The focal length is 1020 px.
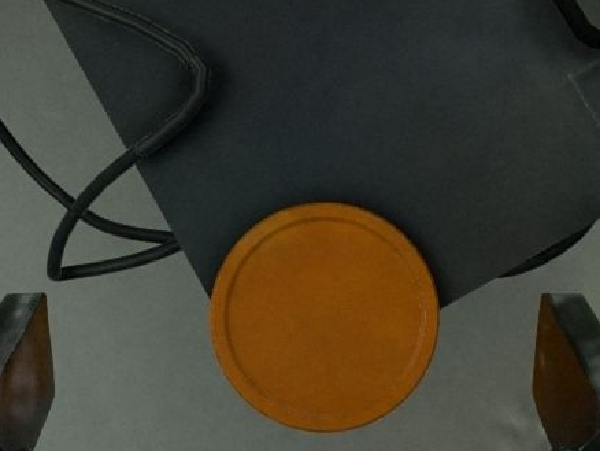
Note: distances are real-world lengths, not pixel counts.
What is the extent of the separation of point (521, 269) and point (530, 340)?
82.7 cm

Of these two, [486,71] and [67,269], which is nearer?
[486,71]

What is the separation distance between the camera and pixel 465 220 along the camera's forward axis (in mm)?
310

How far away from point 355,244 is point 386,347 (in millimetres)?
32

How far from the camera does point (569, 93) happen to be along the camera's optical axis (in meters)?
0.313

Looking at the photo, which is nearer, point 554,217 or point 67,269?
point 554,217

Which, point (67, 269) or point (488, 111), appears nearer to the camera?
point (488, 111)

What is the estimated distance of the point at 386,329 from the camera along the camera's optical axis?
303 mm

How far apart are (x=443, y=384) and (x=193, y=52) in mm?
888

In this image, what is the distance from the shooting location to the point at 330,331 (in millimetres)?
303

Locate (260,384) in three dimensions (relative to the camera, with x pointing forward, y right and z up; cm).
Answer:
(30.2, -1.2, -4.7)

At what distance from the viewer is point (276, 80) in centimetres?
31.4

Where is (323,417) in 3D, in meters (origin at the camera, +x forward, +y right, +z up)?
(0.301, 0.007, -0.057)

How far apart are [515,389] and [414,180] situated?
0.876 meters

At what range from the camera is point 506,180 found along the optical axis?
0.311 metres

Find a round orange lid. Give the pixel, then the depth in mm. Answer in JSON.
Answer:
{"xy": [348, 284], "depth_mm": 304}

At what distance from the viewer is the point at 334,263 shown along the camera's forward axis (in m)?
0.304

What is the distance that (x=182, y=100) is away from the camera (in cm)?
31.4
